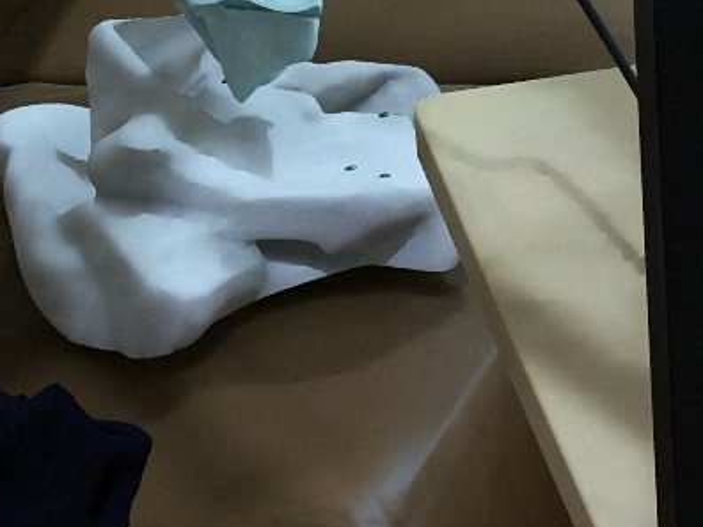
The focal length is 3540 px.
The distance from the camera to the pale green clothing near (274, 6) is 2.03 m.
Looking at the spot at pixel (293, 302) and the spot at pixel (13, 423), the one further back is the spot at pixel (293, 302).
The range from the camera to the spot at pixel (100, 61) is 2.12 m.
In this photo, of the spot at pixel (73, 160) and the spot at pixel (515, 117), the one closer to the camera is the spot at pixel (515, 117).
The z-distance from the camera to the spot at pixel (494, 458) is 1.94 m.
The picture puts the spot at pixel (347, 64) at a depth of 2.21 m.
